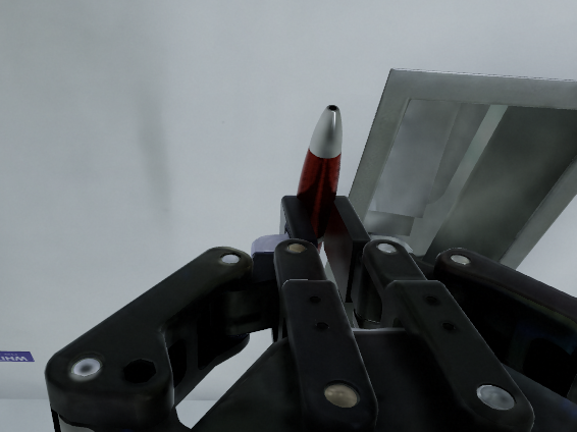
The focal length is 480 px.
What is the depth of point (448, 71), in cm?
27.1
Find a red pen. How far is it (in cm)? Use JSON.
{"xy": [322, 161], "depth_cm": 15.0}
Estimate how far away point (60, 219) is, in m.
0.351
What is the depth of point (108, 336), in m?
0.095
